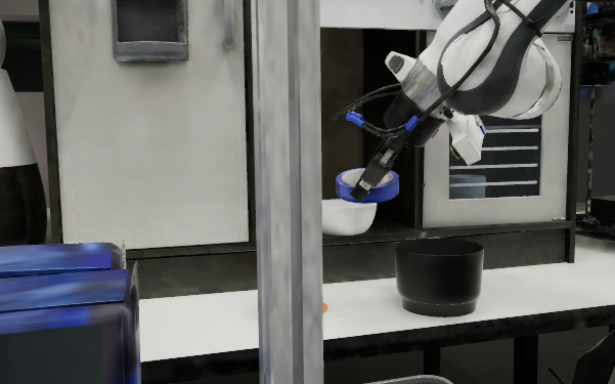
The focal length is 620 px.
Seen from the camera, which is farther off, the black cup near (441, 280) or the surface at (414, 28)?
surface at (414, 28)
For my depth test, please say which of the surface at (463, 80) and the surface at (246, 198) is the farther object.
surface at (246, 198)
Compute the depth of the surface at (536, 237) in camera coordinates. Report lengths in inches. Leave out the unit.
44.9
